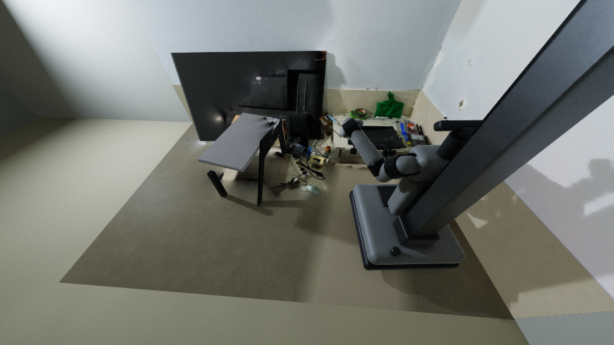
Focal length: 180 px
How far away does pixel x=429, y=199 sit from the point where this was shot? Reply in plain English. I'd estimate 73.6 cm.
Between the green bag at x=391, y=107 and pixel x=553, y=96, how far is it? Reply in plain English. Looks like 136.0 cm.
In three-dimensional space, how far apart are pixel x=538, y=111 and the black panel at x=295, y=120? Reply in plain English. Around 141.4 cm, point to point.
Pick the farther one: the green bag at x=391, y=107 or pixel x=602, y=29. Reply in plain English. The green bag at x=391, y=107 is more distant.
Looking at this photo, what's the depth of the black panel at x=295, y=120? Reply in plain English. Its depth is about 162.8 cm.
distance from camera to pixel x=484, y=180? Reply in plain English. Maybe 54.6 cm.
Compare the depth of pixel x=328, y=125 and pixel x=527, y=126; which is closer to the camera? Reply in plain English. Looks like pixel x=527, y=126.
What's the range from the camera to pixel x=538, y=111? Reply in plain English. It's roughly 38.9 cm from the lens.
